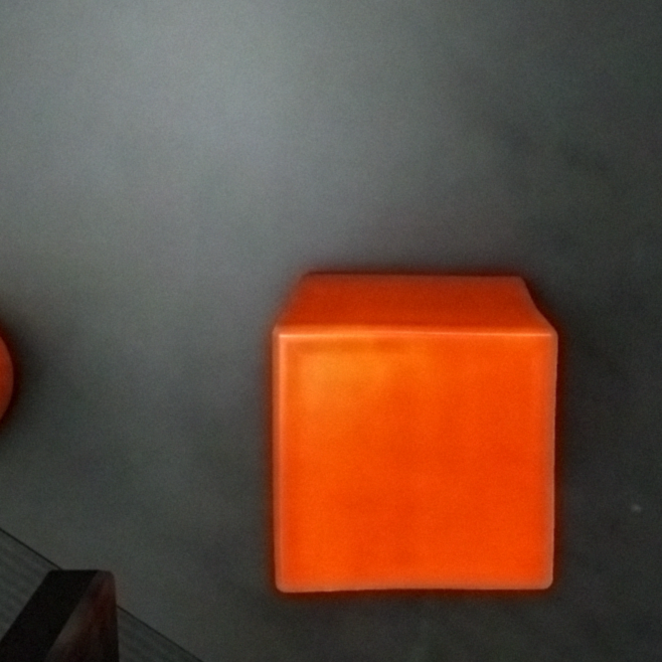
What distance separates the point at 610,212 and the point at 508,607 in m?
0.090

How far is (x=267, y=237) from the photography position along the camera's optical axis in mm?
198

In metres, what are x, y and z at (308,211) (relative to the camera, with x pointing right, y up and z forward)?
(-0.005, 0.025, 0.196)

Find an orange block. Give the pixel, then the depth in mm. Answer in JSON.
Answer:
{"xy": [447, 370], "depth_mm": 156}

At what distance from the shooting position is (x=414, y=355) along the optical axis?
156 mm

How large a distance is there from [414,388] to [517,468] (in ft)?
0.072

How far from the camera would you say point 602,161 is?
19.0 cm

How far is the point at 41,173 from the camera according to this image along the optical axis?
19.8 cm

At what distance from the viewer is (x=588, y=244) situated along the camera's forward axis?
0.194 metres

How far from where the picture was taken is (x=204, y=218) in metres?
0.198

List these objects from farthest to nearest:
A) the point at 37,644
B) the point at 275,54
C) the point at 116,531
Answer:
the point at 116,531 > the point at 275,54 > the point at 37,644

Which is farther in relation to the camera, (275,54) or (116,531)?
(116,531)

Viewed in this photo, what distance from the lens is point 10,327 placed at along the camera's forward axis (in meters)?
0.207

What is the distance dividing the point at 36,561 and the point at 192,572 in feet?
2.987

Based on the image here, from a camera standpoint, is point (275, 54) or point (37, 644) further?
point (275, 54)

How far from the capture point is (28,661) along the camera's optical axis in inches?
3.61

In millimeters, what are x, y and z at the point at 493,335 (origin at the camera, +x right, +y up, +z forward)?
(26, -1, 154)

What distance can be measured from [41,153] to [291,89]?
53 millimetres
